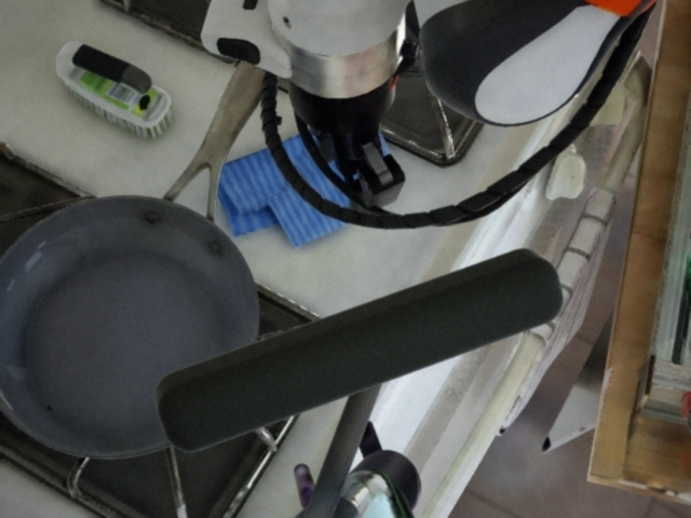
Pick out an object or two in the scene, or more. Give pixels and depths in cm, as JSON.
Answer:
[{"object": "stove knob", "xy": [563, 178], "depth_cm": 114.2}, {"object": "burner grate", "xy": [76, 473], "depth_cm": 92.9}]

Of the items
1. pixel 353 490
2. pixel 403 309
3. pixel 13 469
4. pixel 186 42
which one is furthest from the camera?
pixel 186 42

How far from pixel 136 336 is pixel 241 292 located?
0.285 ft

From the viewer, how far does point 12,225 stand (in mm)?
1083

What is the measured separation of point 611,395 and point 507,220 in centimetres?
17.8

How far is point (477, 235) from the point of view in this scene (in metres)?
1.04

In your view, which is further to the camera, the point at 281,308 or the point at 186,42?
the point at 186,42

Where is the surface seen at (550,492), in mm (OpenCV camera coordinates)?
(302, 345, 1881)

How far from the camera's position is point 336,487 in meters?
0.52

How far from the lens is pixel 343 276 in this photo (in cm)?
103.8

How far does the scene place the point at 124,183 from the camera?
42.51 inches

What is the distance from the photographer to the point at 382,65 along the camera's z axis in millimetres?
814

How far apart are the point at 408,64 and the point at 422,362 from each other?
37.0 cm

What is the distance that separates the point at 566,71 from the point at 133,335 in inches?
16.71

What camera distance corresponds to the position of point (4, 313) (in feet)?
3.15

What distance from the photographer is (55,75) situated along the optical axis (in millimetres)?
1130

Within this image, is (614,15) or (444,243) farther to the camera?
(444,243)

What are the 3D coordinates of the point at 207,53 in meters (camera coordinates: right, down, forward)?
(-0.123, -0.183, 1.136)
